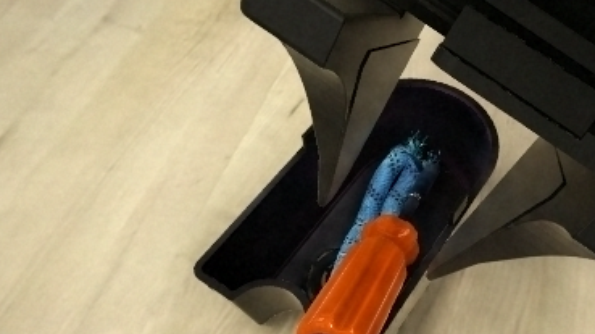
pixel column 545, row 317 depth from viewpoint: 11.2in.
farthest of pixel column 187, row 18 and pixel column 547, row 258: Pixel column 187, row 18.
shallower of pixel column 28, row 89 and pixel column 350, row 105: Pixel column 350, row 105.
sensor-to-pixel column 187, row 58 distance: 17.9in.
